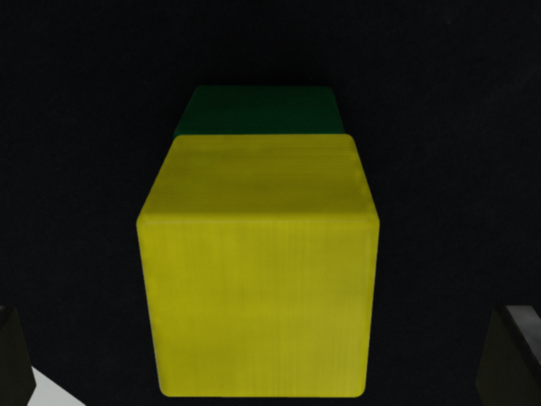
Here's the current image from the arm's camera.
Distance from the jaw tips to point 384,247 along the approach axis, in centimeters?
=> 9.6 centimeters.
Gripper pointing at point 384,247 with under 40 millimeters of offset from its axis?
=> No.
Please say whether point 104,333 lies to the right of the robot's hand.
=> No.
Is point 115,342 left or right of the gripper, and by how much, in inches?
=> Left 2.7 inches.
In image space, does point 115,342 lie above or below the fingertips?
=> Below.
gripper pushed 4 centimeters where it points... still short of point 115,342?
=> Yes.
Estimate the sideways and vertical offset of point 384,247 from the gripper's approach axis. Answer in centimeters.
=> Right 5.0 centimeters, then down 4.9 centimeters.
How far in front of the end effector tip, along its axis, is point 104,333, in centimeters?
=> 9.8 centimeters.
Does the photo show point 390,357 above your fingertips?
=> No.
